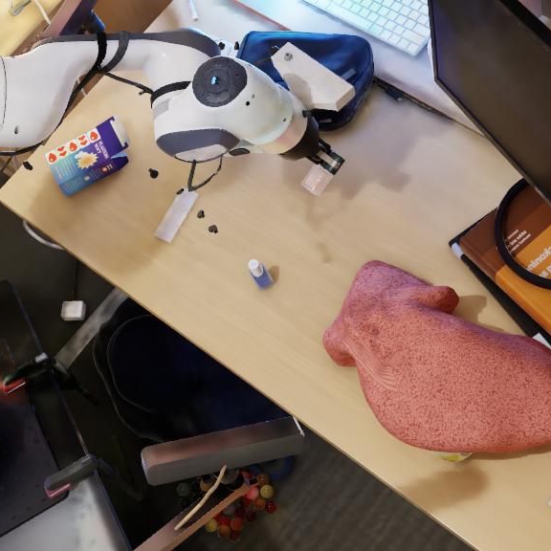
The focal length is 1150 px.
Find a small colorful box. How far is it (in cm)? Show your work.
Position in the image: (76, 174)
Endpoints: (54, 177), (128, 136)
Span in pixels = sqrt((128 - 54)**2 + (177 - 136)**2) = 85 px
Real span ~ 14.5 cm
Depth = focal length * real span / span in pixels = 1150 * 14.5 / 85 = 196.2 cm
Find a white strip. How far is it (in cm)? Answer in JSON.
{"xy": [178, 217], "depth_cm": 192.1}
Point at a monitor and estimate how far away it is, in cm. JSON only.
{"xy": [520, 89], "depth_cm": 148.2}
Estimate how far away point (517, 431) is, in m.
1.535
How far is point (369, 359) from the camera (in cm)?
157.3
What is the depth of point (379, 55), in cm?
196.5
